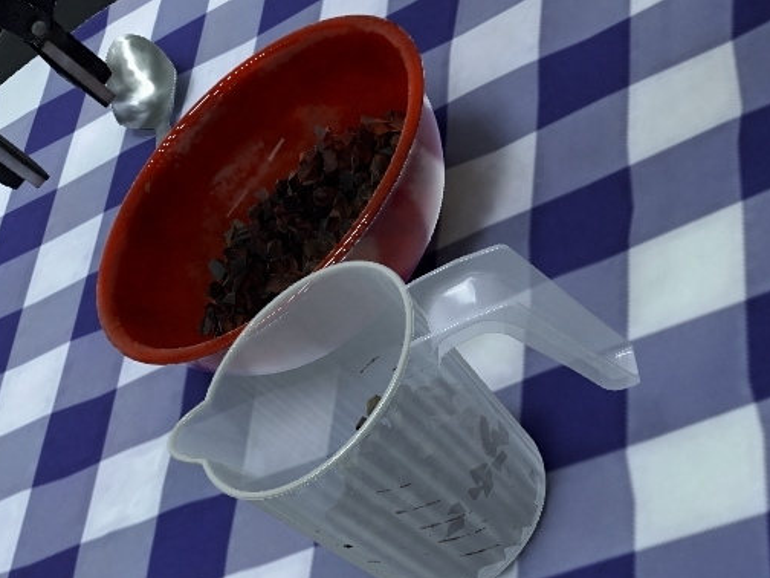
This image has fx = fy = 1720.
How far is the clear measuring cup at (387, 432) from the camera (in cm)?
51.5
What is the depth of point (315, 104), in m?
0.722
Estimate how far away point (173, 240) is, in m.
0.722
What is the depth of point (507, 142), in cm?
67.1
